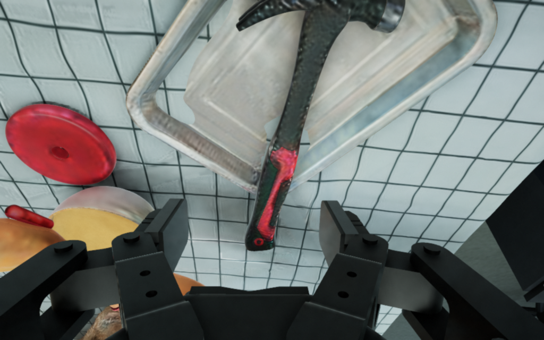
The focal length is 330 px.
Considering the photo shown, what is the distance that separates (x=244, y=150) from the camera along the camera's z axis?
0.328 meters

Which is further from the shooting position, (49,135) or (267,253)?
(267,253)

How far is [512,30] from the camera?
0.794ft

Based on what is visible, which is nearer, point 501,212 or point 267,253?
point 267,253

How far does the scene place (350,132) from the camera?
0.975ft

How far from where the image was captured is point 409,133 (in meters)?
0.311

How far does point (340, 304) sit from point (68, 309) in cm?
8.3

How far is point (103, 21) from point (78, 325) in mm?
216

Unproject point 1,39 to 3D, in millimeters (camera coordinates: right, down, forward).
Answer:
(-208, -100, 255)

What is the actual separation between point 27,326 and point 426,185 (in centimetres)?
36.1

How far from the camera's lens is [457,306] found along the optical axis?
0.279 feet

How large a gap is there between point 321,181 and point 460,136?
138 mm

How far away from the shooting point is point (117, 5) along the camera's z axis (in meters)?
0.234

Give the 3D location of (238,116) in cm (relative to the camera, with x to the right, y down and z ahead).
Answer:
(-3.0, -4.8, 30.0)

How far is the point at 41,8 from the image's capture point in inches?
9.29

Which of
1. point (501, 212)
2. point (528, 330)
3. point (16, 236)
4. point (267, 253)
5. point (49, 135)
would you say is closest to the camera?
point (528, 330)

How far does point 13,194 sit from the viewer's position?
38.3 cm
